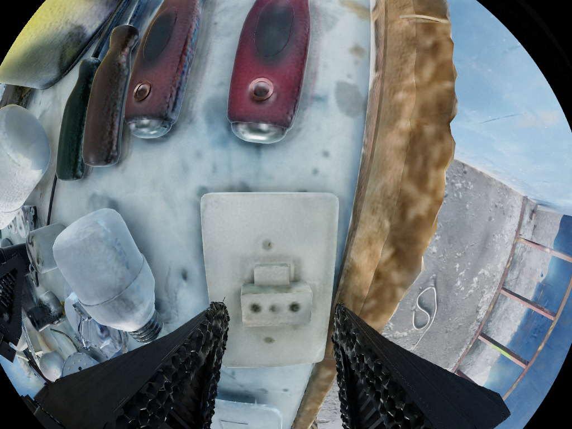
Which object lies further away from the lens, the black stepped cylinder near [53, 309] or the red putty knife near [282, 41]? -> the black stepped cylinder
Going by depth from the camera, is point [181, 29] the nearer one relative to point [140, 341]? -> yes
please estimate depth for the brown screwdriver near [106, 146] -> approximately 91 mm
